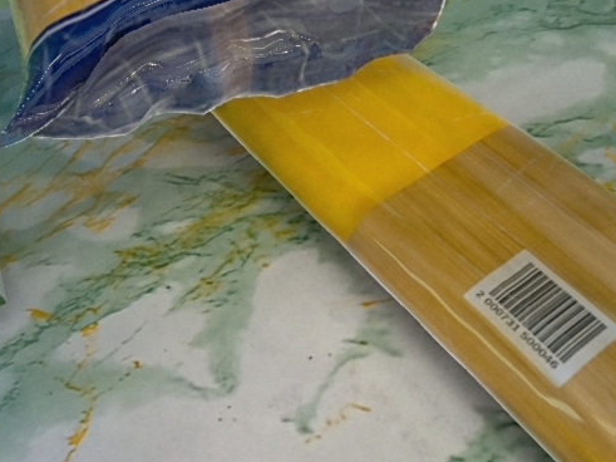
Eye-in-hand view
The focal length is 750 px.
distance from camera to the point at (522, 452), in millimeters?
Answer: Its depth is about 225 millimeters.
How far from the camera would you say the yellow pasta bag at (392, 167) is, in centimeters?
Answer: It's about 25.4 centimeters away.
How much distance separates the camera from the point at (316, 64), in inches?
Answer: The depth is 5.4 inches.
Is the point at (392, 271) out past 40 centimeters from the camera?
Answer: No.
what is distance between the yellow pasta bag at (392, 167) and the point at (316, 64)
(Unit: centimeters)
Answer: The distance is about 12.1 centimeters.
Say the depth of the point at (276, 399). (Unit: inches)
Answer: Around 9.7 inches.
